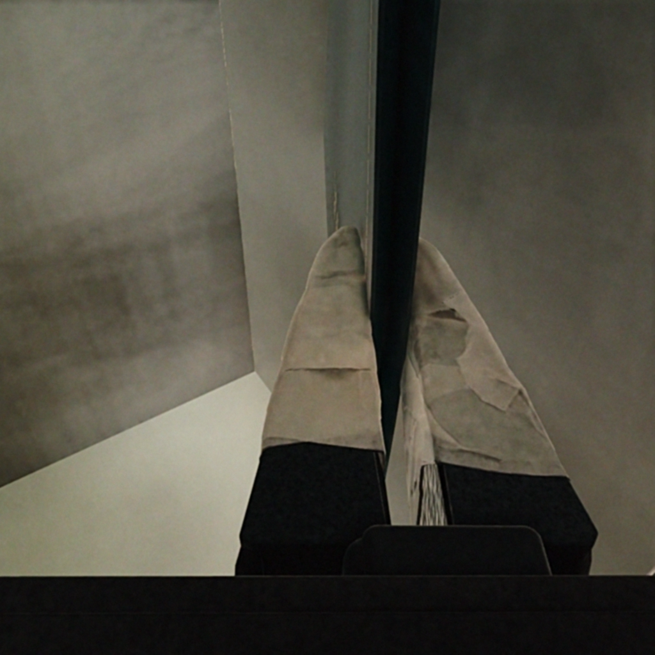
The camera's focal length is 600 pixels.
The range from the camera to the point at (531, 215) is 29.2cm.
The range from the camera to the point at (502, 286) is 32.8cm.
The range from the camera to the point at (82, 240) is 54.4cm.
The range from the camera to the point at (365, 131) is 10.1cm.
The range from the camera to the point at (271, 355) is 71.5cm.
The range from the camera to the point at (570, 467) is 33.7cm.
